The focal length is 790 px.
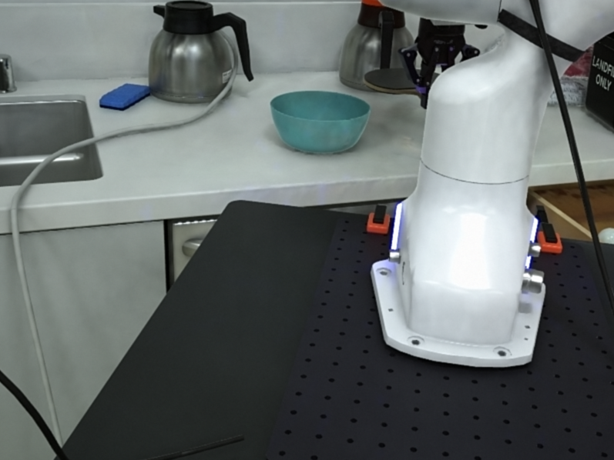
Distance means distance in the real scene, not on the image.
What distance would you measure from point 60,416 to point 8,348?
5.99 inches

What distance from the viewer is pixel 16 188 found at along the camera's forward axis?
1145mm

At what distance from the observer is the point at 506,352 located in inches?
28.85

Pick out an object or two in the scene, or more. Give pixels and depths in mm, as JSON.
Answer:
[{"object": "teal bowl", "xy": [302, 114], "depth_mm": 1421}, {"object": "steel container", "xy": [194, 59], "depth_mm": 1502}, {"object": "power cord", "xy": [35, 334], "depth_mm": 1086}]

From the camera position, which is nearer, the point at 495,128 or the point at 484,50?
the point at 495,128

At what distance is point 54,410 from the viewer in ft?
3.648

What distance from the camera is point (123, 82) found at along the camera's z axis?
64.82 inches

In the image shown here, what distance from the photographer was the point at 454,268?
736mm

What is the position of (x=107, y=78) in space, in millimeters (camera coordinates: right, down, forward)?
(-415, -316, 1666)

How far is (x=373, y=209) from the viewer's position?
1.275 meters

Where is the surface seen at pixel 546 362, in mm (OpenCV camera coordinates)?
(227, 126, 745)

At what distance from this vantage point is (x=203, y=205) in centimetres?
117.3

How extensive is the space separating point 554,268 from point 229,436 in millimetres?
454

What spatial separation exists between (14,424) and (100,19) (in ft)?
2.674

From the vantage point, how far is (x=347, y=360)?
0.735 m

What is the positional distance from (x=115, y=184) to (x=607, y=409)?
764 millimetres

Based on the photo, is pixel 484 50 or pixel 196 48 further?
pixel 484 50

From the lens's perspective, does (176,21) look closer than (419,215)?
No
